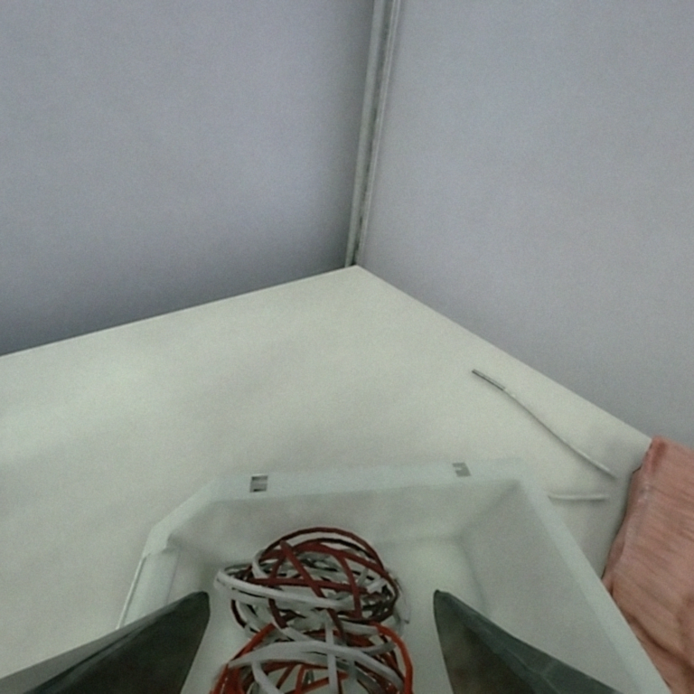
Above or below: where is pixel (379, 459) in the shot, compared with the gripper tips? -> In the shot, pixel (379, 459) is above the gripper tips.
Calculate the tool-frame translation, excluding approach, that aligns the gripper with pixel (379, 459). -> You'd move 3.5 cm right and 2.6 cm down.
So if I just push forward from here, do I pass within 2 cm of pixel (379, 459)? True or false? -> false
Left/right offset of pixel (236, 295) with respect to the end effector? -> 14.8 cm left or so.
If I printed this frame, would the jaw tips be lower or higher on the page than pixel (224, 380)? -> The jaw tips are lower in the frame.
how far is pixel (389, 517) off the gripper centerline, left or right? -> For pixel (389, 517): 3.1 cm right.
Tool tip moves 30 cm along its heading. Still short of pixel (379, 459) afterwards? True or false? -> false
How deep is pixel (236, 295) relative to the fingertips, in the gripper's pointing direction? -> Around 33.2 cm forward.
